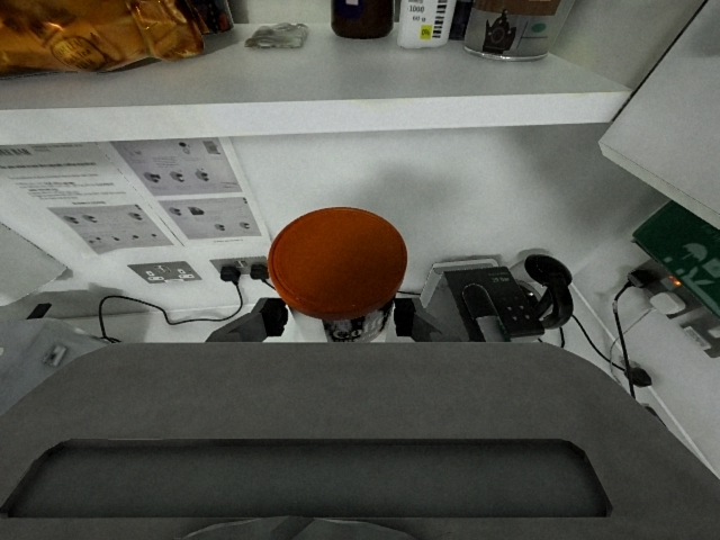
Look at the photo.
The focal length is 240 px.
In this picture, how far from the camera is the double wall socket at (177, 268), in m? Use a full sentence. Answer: The z-distance from the camera to the double wall socket at (177, 268) is 0.635 metres.
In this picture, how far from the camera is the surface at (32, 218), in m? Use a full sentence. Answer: The z-distance from the camera to the surface at (32, 218) is 0.480 metres.
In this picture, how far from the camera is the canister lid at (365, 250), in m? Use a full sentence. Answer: The z-distance from the camera to the canister lid at (365, 250) is 0.131 metres.
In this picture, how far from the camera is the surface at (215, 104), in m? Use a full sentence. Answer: The z-distance from the camera to the surface at (215, 104) is 0.137 metres.
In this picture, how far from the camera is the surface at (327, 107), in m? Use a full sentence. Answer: The z-distance from the camera to the surface at (327, 107) is 0.144 metres.
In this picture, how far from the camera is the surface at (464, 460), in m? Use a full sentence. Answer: The z-distance from the camera to the surface at (464, 460) is 0.063 metres.
